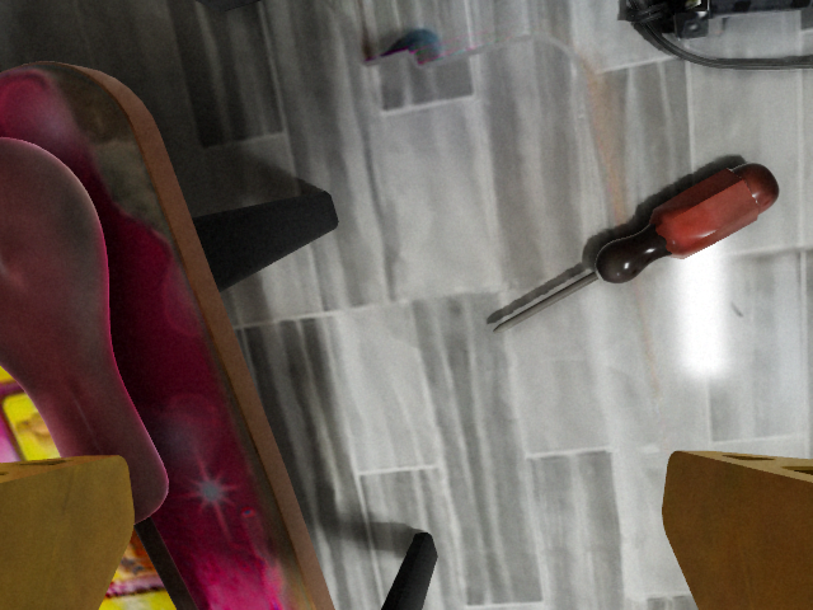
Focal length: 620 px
Q: From the wrist camera view, is the reddish-brown handled screwdriver at 699,220 on the gripper's left side?
A: No.
Q: Quick one: lateral offset from the jaws to the spot at pixel 741,178? I need it in millimeters.
A: right 207
Q: where's the spot at pixel 766,203 from the tool tip, lateral vertical and depth
I need it in millimeters.
A: right 224 / up 22 / forward 295
Q: Along the gripper frame's vertical axis, how far is the reddish-brown handled screwdriver at 699,220 from where the gripper points? I need it in millimeters.
A: up 11
Q: In this picture, the spot at pixel 565,37 is left of the gripper or right?
A: right
Q: How much farther forward along the tool axis is the reddish-brown handled screwdriver at 699,220 than the fingertips? I need it in millimeters. Number only.
A: 297
Q: With 710 millimeters more along my pointing direction, would I still be short of the spot at pixel 565,37?
A: No.
